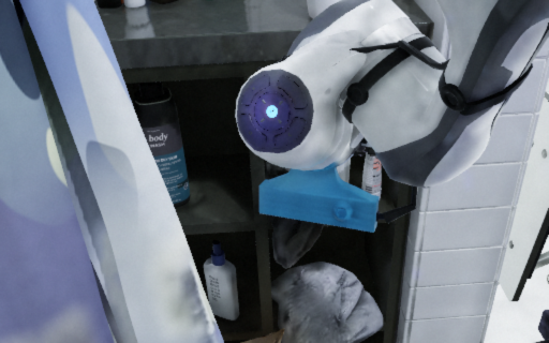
Could you check which is nearer to the camera, the point at (446, 189) or the white bottle at (218, 289)? Answer in JSON.
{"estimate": "point at (446, 189)"}
Quick one: depth of the point at (476, 195) (centimeters)? Answer in JSON.
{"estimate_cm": 79.0}
Distance from camera to the point at (483, 103): does it exceed 90 centimetres? Answer in JSON.
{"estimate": false}
How long would a straight line from the white bottle at (218, 289) to the point at (287, 199) be (centimeters)? Answer in JSON.
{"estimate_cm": 38.0}
How far into the scene is the point at (287, 199), counting from the camera (centimeters)? Answer in JSON.
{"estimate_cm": 63.0}
